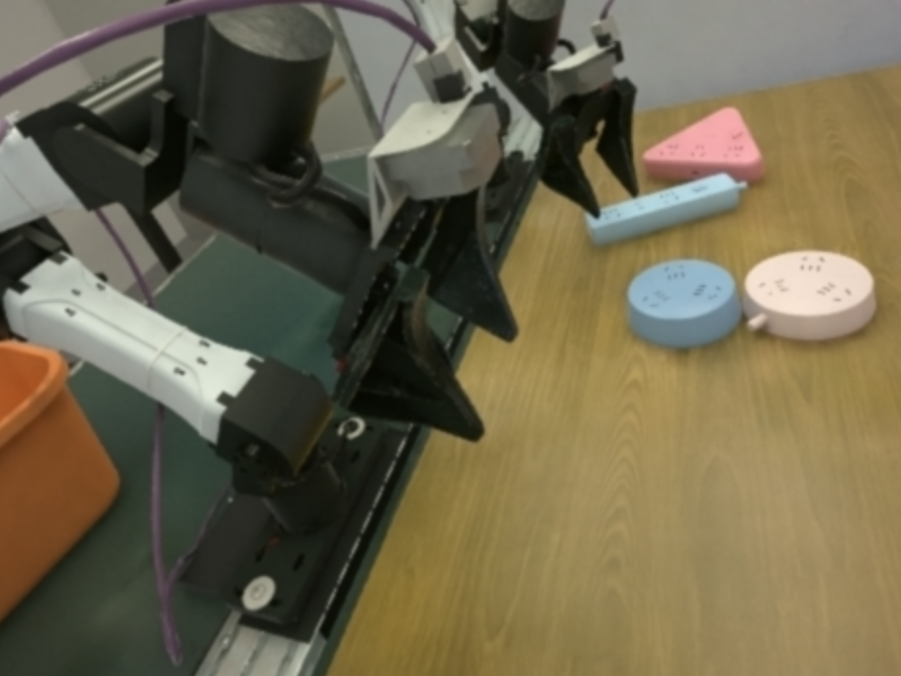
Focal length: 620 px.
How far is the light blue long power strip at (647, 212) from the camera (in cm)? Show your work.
Real size ~ 19.2 cm
Edges: (588, 230), (746, 185)
Size in pixels = sqrt((746 - 588)**2 + (230 - 185)**2) = 164 px
Distance = focal length * real size / size in pixels = 620 * 19.2 / 164 = 72.6 cm
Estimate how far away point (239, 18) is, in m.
0.272
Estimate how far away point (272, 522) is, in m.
0.553
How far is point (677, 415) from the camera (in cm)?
53.1
